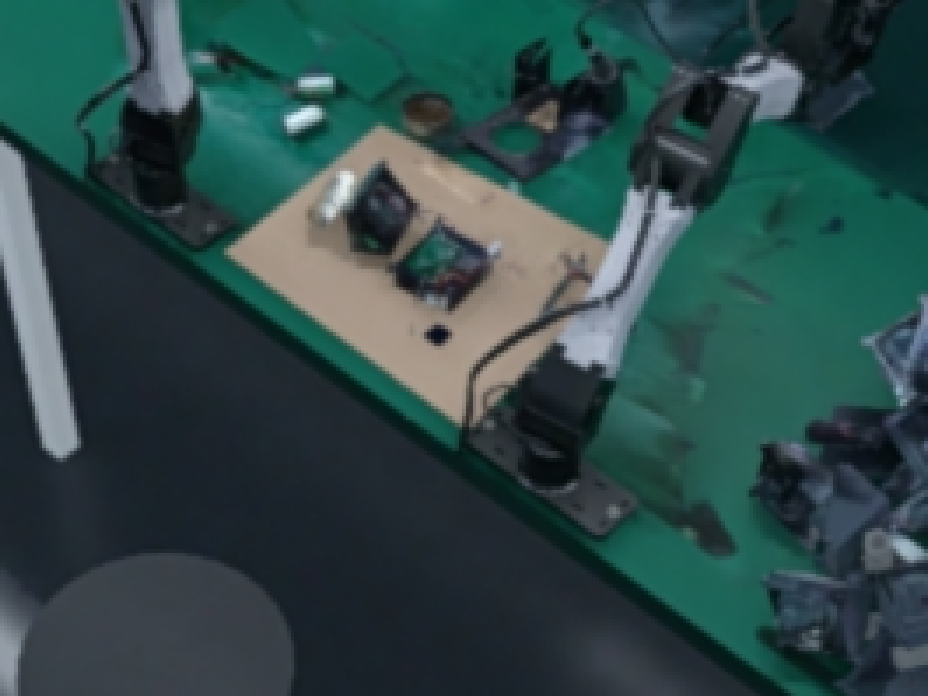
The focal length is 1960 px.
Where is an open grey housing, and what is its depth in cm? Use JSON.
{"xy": [807, 606], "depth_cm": 193.4}
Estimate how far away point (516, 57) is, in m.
2.440
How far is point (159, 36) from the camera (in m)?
2.177
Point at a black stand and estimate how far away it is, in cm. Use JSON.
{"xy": [590, 110], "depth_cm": 241.2}
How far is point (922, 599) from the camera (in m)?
1.860
